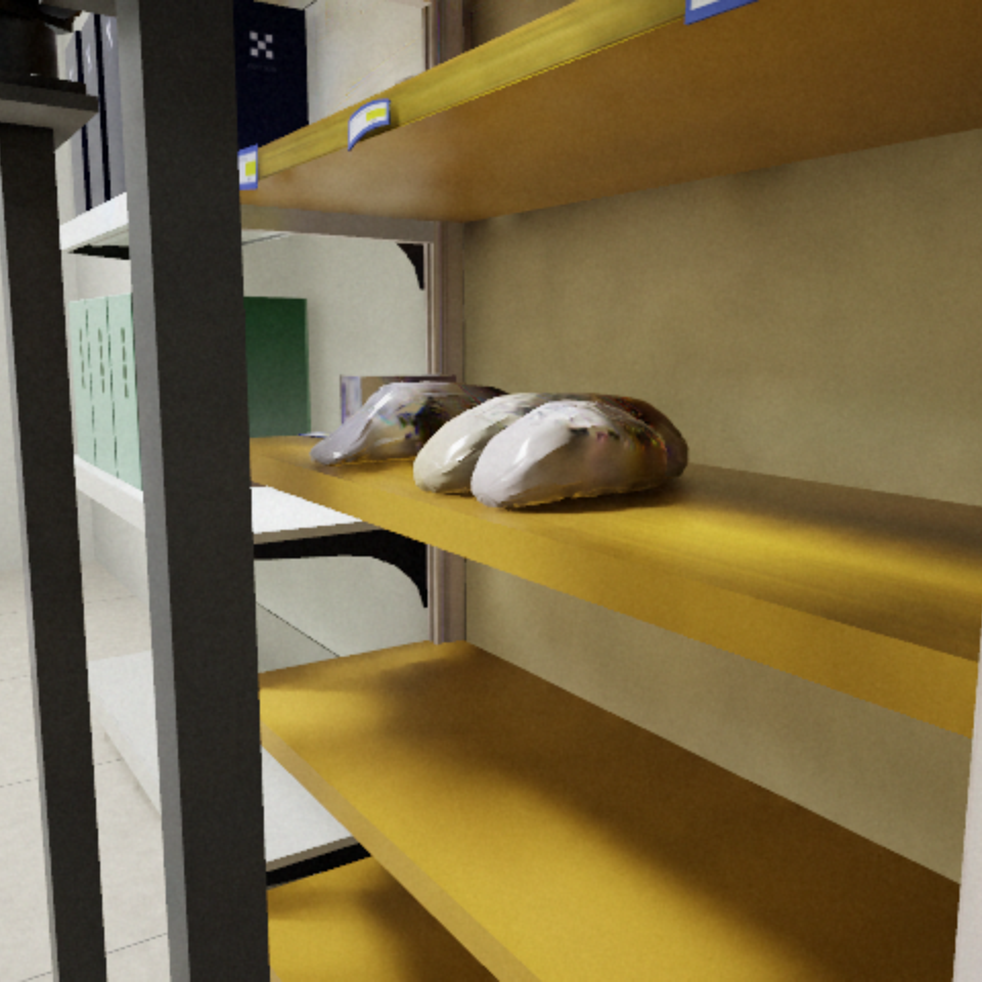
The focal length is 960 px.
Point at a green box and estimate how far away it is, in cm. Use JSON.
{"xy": [101, 369], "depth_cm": 156.4}
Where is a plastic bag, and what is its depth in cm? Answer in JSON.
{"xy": [584, 467], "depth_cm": 64.2}
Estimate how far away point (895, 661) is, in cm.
36.3
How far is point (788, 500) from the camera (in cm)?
67.7
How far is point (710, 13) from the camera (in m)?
0.40
